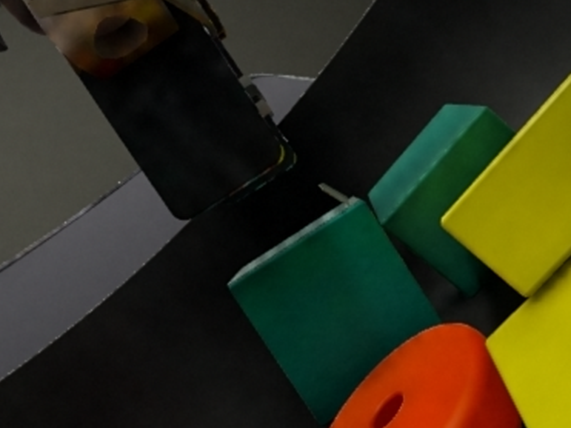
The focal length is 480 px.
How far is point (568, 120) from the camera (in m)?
0.061
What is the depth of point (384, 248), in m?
0.091
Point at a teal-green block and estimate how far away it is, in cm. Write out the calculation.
Pixel: (316, 288)
Endpoints: (266, 343), (398, 255)
Span in pixels = sqrt((398 - 266)**2 + (343 - 255)**2) = 159 px
True span ~ 3.0 cm
Depth = focal length * true span / span in pixels = 480 * 3.0 / 159 = 9.1 cm
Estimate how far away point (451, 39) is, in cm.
13.9
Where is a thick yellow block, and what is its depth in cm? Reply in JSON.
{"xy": [553, 203], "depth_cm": 6.1}
